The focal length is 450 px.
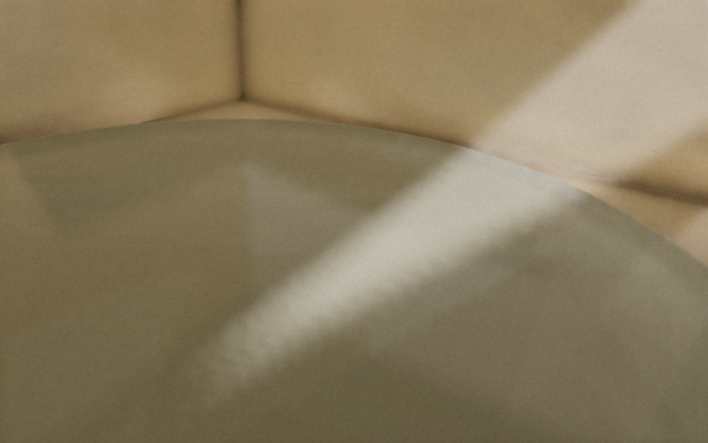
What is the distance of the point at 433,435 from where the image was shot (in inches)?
3.73

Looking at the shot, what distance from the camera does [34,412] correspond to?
0.093 meters

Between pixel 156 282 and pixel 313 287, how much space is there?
0.047m

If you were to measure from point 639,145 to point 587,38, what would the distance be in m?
0.065

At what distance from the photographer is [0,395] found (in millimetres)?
96

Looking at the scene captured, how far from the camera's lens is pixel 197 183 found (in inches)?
7.97

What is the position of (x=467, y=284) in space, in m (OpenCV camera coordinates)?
(0.037, 0.020, 0.146)

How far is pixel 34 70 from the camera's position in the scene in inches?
9.28

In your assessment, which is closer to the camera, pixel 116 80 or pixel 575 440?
pixel 575 440

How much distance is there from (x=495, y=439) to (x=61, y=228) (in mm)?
155

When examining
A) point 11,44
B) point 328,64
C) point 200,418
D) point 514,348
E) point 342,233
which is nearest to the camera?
point 200,418

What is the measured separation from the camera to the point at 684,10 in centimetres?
21.6

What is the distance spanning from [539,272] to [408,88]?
0.596ft

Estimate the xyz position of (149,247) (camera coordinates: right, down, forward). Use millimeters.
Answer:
(-69, 9, 152)

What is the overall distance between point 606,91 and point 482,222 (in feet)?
0.405

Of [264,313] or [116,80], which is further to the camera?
[116,80]

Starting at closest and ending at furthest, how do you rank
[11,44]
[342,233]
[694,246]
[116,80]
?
1. [342,233]
2. [694,246]
3. [11,44]
4. [116,80]

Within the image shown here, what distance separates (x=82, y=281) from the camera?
5.24 inches

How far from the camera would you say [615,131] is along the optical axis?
0.248 meters

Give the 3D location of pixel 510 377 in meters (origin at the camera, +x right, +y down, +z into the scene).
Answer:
(0.039, 0.039, 0.111)

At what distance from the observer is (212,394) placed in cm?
10.0

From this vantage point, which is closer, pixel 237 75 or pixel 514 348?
pixel 514 348

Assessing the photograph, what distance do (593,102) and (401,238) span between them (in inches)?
6.20
